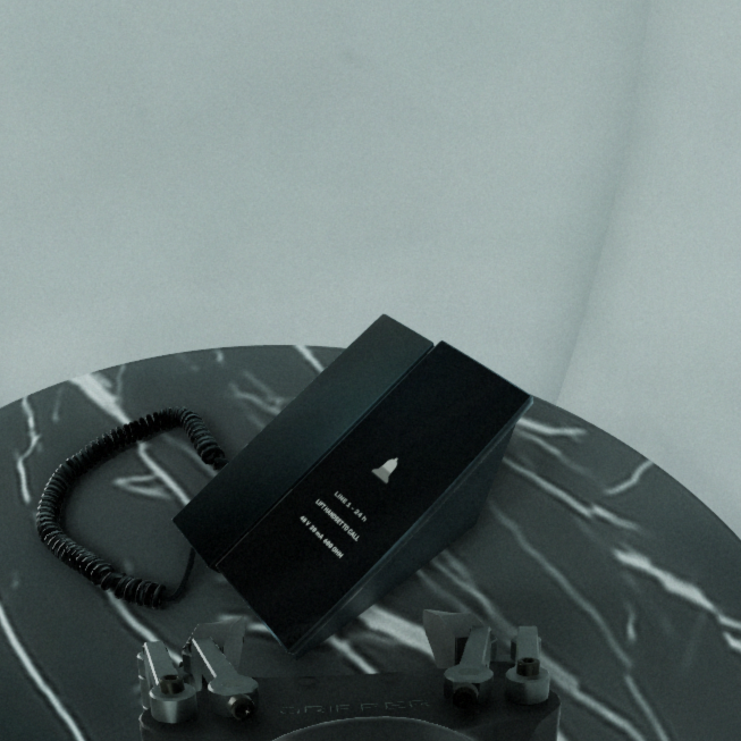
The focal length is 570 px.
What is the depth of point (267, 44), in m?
0.501
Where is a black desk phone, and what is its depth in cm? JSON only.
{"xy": [435, 479], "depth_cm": 29.7}
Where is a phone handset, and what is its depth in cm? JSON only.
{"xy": [264, 472], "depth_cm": 33.3}
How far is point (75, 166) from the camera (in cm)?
54.6
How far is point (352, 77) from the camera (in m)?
0.544
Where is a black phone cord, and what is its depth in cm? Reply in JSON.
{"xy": [75, 468], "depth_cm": 38.9}
